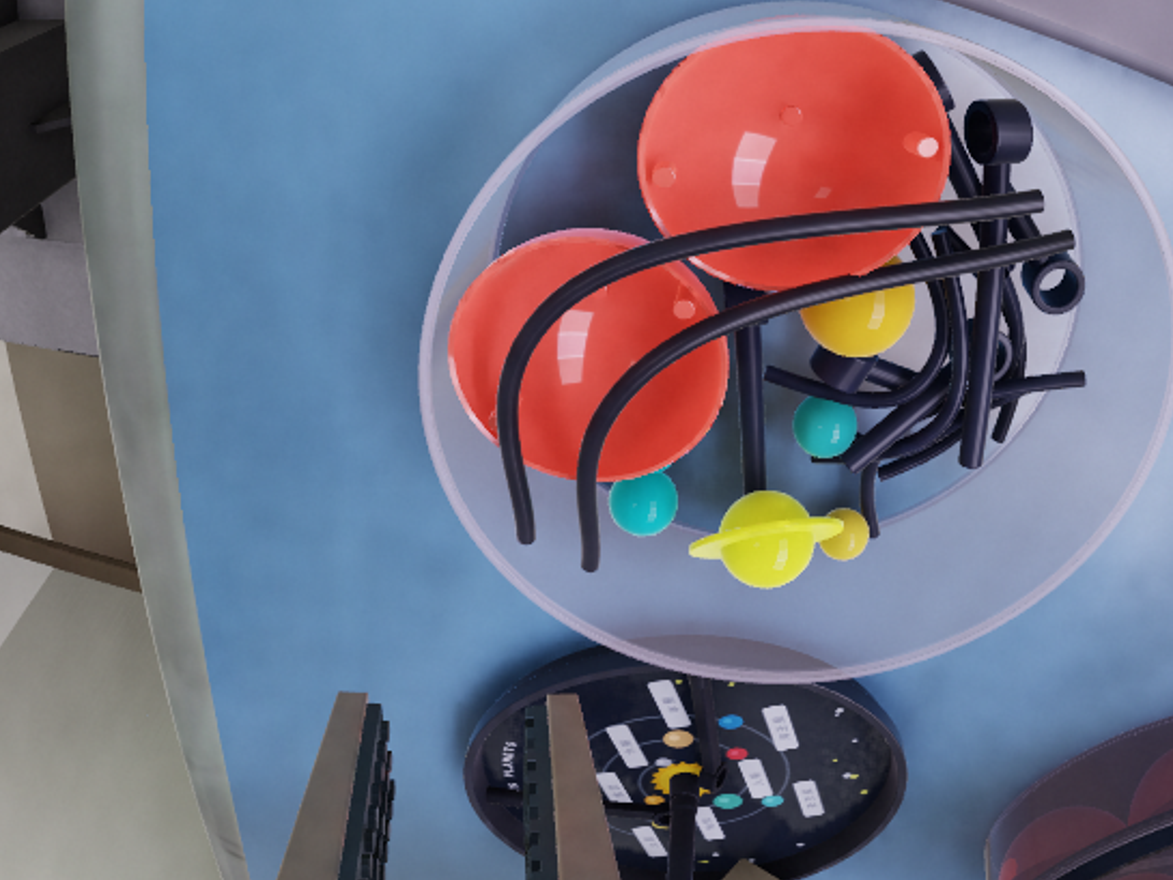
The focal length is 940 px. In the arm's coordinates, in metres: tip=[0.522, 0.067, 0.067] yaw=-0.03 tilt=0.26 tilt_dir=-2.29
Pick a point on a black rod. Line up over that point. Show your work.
Black rod: pixel (679, 876)
Going straight down, the gripper lands at: (516, 513)
Gap right in the picture ≈ 0.048 m
Gap up in the picture ≈ -0.118 m
Picture right, in the arm's axes = (cos(yaw), sin(yaw)) = (cos(-0.03), sin(-0.03)) = (1.000, -0.030)
Picture up, in the arm's axes = (-sin(yaw), cos(yaw)) = (0.030, 1.000)
Move = gap right × picture right + gap up × picture up = 0.048 × (1.000, -0.030) + (-0.118) × (0.030, 1.000) = (0.044, -0.119) m
Target = tip + move = (0.522, 0.067) + (0.044, -0.119) = (0.566, -0.052) m
Distance to move = √(0.044² + (-0.119)²) = 0.127 m
Lined up before moving (within 0.02 m)? 0.127 ≥ 0.02, so no
